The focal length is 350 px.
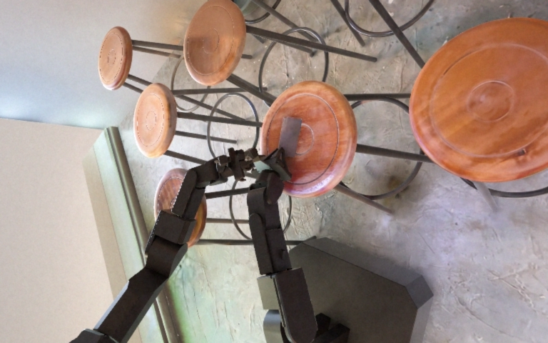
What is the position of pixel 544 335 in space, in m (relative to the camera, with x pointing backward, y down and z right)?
(-1.236, 0.580, 0.959)

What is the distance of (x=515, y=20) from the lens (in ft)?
2.17

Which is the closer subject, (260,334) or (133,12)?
(260,334)

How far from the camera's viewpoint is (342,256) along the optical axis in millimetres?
1509

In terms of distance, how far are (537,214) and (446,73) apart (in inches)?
33.85

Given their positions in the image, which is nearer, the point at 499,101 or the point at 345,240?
the point at 499,101

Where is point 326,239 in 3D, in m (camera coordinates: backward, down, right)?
(-1.720, 0.336, 0.259)

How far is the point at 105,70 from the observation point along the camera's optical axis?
1756mm

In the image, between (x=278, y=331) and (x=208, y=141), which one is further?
(x=208, y=141)

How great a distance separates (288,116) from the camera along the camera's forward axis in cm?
101.8

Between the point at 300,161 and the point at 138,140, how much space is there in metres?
0.87

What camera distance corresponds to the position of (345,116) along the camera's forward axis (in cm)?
89.5

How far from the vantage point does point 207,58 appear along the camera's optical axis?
1.26 metres

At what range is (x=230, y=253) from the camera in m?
2.27

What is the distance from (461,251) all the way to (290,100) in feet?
3.18

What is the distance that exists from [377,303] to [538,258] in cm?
59.4

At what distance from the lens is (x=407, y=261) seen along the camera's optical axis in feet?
5.07
